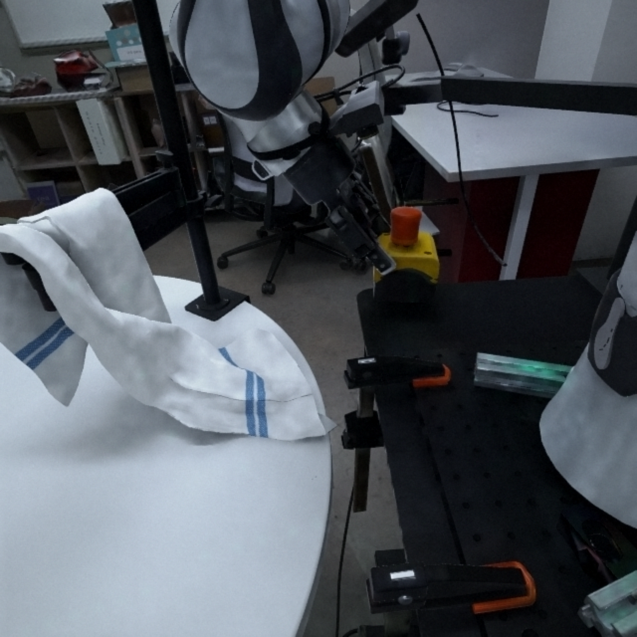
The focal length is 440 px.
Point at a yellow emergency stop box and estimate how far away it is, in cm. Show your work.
Pixel: (419, 255)
Edges: (405, 302), (408, 207)
Apparent size = √((408 - 405)² + (302 - 207)²) = 95 px
Actual size ≈ 11.5 cm
Distance = focal length · actual size / apparent size = 440 · 11.5 / 95 = 53.3 cm
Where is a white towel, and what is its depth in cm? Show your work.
Pixel: (103, 267)
Edges: (4, 225), (239, 432)
Apparent size = √((239 - 4)² + (432 - 225)²) = 313 px
Actual size ≈ 31.8 cm
Distance = focal length · actual size / apparent size = 440 · 31.8 / 313 = 44.7 cm
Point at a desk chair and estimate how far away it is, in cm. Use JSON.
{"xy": [280, 216], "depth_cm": 209.9}
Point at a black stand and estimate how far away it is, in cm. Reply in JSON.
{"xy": [151, 49], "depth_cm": 52.6}
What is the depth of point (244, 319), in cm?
71.7
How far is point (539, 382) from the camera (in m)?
0.42
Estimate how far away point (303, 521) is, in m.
0.43
